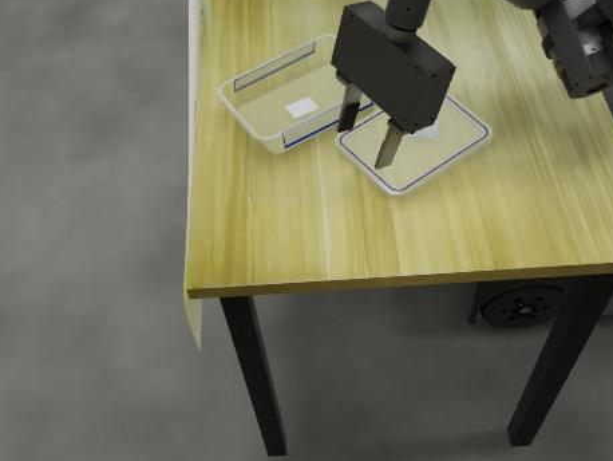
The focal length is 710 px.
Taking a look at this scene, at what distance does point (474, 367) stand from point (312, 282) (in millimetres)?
836

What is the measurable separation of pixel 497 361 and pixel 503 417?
0.130 m

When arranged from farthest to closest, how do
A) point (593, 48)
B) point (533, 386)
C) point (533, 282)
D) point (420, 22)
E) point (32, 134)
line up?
point (32, 134)
point (533, 282)
point (533, 386)
point (593, 48)
point (420, 22)

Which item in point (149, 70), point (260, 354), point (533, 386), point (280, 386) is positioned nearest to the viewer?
point (260, 354)

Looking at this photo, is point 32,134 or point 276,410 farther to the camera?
point 32,134

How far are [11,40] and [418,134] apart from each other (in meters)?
1.914

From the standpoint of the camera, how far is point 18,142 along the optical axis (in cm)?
212.4

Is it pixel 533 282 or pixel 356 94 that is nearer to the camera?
pixel 356 94

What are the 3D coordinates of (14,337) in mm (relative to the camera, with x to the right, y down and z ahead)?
(-726, 264, 1725)

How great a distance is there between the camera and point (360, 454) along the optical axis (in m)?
1.511

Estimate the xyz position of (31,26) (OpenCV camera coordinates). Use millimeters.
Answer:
(-981, -728, 2465)

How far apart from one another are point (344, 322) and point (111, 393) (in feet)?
1.865

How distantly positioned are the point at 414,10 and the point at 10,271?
143.5 cm

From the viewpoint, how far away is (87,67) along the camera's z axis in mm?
2310

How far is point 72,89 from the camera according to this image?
2252 millimetres

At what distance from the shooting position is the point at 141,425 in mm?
1574

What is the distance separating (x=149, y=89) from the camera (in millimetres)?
2228

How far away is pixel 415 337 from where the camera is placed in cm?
166.5

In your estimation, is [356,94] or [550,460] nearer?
[356,94]

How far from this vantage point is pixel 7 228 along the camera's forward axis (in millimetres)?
1929

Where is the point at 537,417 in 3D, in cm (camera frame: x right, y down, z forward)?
(43.7, 35.4, 137.6)

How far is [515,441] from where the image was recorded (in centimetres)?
147.9

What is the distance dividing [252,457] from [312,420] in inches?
6.02
